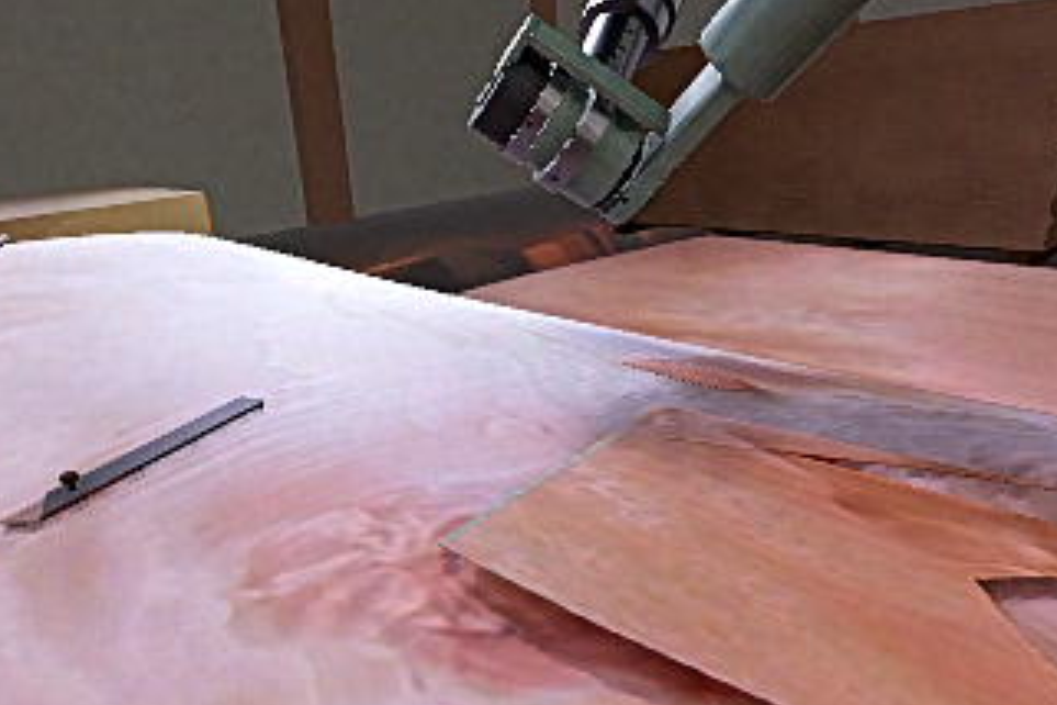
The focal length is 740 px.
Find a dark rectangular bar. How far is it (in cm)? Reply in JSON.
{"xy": [77, 482], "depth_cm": 39.2}
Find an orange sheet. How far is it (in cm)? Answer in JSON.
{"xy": [798, 627], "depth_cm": 23.6}
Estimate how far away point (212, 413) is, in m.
0.47
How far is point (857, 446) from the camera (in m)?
0.39
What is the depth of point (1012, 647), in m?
0.23
